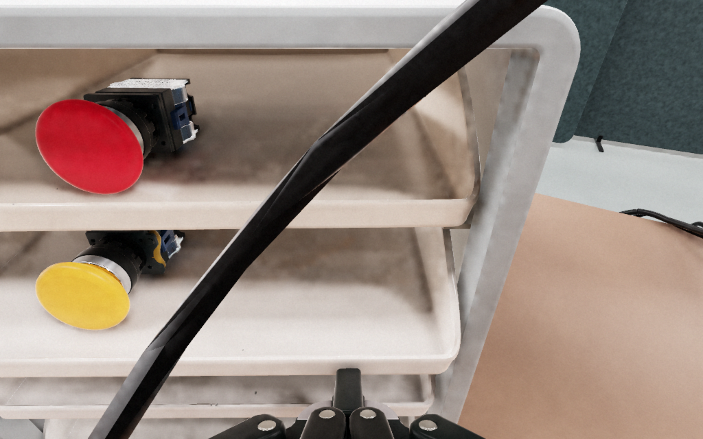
Operator: For this image, determine the depth of the red push button @ x=110, y=151.
Robot: I'd say 0.15 m.
Operator: how far away is the yellow push button @ x=82, y=304 from the red push button @ x=110, y=151
Robot: roughly 0.07 m
Operator: Tell me the distance from the camera to the yellow push button @ x=82, y=304.
Robot: It's 0.17 m away.
